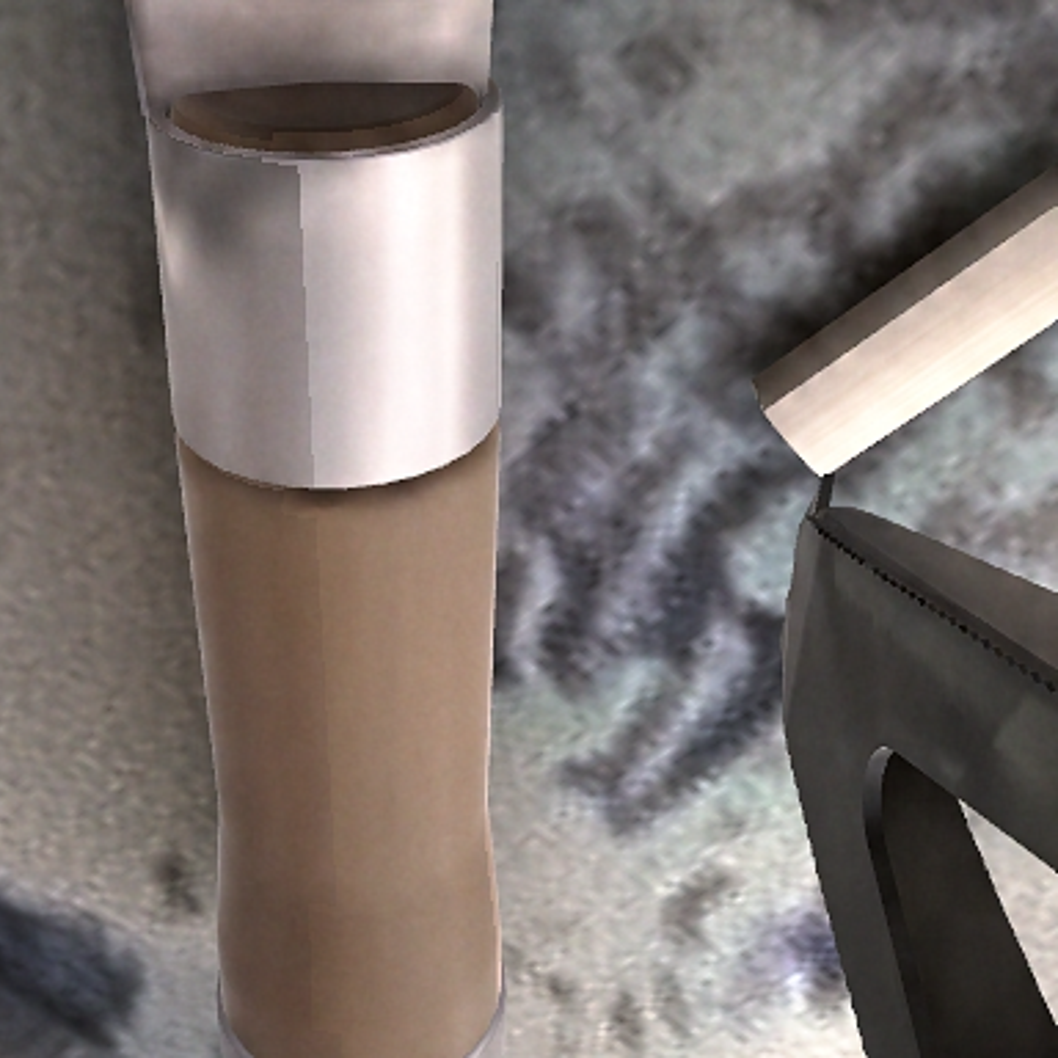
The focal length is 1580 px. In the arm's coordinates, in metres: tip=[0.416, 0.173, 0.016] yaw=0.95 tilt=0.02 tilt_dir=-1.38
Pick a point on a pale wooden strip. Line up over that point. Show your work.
Pale wooden strip: at (1015, 271)
Spot straight below the gripper: (285, 373)
Offset right in the image ≈ 0.071 m
Offset up in the image ≈ -0.002 m
Image right, in the arm's axes = (cos(yaw), sin(yaw)) = (cos(0.95), sin(0.95)) = (0.582, 0.813)
Image up, in the arm's axes = (-sin(yaw), cos(yaw)) = (-0.813, 0.582)
Move = offset right · image right + offset up · image up = 0.071 · (0.582, 0.813) + (-0.002) · (-0.813, 0.582) = (0.043, 0.057) m
Goal = tip + move = (0.416, 0.173) + (0.043, 0.057) = (0.459, 0.230) m
Length of the move = √(0.043² + 0.057²) = 0.071 m
Lined up before moving (within 0.02 m)? 0.071 ≥ 0.02, so no
